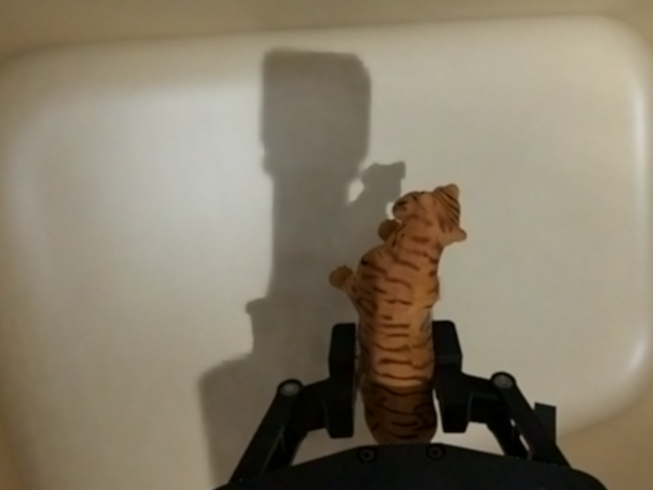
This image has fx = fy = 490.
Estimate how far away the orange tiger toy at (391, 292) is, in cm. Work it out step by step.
Physical span ≈ 7.6 cm
Edges: (370, 433), (407, 193)
Span in the image = √((407 - 370)² + (433 - 193)²) = 243 px
Depth = focal length · physical span / span in the image = 490 · 7.6 / 243 = 15.3 cm
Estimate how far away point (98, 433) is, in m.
0.223
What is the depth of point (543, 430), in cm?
12.6
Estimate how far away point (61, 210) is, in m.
0.206
